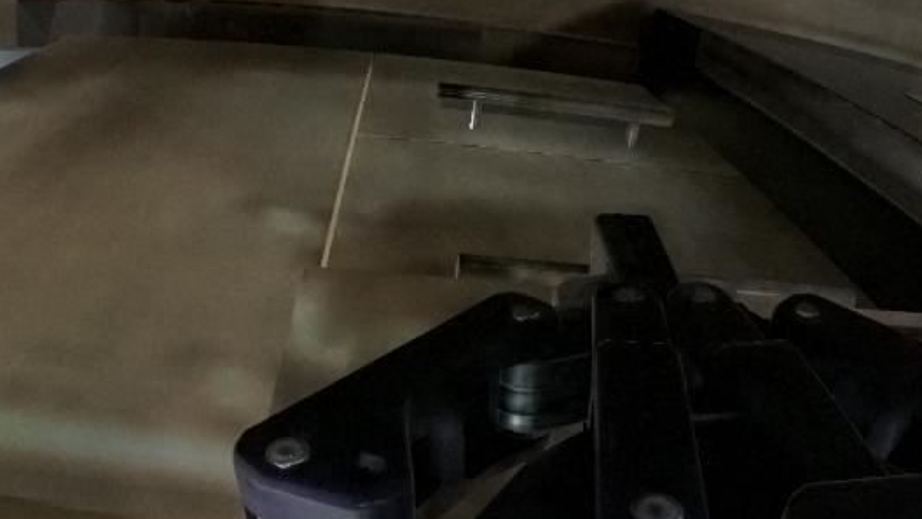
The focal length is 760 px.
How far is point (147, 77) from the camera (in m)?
0.606
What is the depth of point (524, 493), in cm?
8.9
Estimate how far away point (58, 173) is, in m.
0.399
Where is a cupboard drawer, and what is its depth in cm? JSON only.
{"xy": [631, 133], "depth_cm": 59.2}
